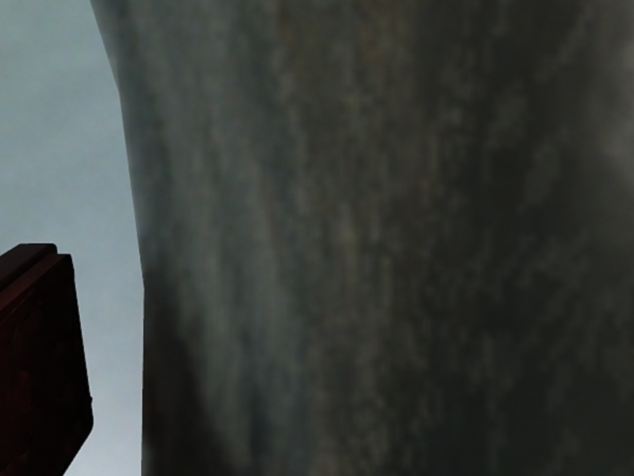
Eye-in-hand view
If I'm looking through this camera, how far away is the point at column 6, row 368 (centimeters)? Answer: Its depth is about 6.4 cm.
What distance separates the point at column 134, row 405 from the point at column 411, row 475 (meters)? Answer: Roughly 0.285 m.
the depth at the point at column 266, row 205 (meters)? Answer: Somewhere near 0.047 m.
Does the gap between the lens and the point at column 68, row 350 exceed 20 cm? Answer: Nope
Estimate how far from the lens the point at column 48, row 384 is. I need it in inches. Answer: Roughly 2.8 in.
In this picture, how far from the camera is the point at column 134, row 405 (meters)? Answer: Roughly 0.307 m from the viewpoint.
